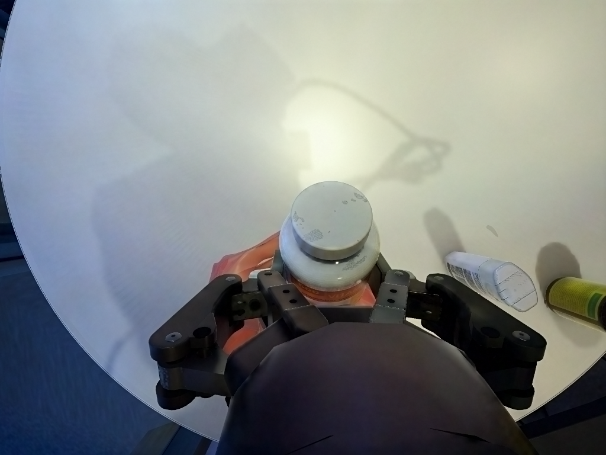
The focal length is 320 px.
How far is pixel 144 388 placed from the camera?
42.8 centimetres

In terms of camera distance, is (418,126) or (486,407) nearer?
(486,407)

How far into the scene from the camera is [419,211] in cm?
40.5

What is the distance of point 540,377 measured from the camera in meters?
0.399

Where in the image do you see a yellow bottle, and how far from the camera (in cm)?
(563, 296), 36.6 cm

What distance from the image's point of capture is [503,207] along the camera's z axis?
1.309 ft

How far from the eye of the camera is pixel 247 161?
41.6 centimetres

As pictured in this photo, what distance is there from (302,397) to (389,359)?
1.9 cm

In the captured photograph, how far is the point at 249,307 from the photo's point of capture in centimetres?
15.8

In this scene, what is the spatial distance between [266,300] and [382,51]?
0.382m

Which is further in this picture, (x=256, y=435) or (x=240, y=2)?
(x=240, y=2)

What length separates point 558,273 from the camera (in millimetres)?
397

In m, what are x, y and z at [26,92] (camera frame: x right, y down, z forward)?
(-0.375, -0.182, 0.432)

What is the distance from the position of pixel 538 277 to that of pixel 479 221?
101 mm

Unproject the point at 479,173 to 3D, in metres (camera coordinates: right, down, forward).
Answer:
(0.221, -0.067, 0.400)

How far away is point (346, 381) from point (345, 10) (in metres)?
0.464

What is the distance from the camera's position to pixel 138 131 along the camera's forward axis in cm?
42.4
